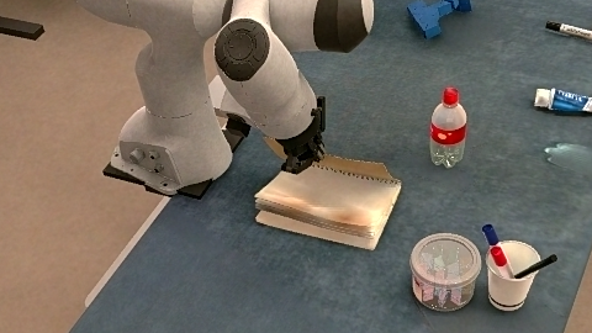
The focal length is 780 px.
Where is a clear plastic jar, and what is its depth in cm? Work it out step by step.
Position in the image: (460, 257)
Endpoints: (409, 261), (480, 261)
Span in the image = 480 - 409 = 71 px
Real span: about 9.9 cm
Depth = focal length * real span / span in the image = 780 * 9.9 / 71 = 108.8 cm
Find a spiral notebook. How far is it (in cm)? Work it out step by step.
Position in the image: (341, 196)
Endpoints: (271, 181), (392, 210)
Span in the image = sqrt((392 - 271)^2 + (210 - 181)^2) = 124 px
Real span: about 20.9 cm
Depth = focal length * real span / span in the image = 780 * 20.9 / 124 = 131.5 cm
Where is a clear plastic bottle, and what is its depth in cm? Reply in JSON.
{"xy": [445, 130], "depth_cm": 125.7}
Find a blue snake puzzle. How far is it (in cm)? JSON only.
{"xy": [428, 21], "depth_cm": 157.3}
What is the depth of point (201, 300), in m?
1.196
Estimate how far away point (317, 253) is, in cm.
123.3
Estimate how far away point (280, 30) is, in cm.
94.5
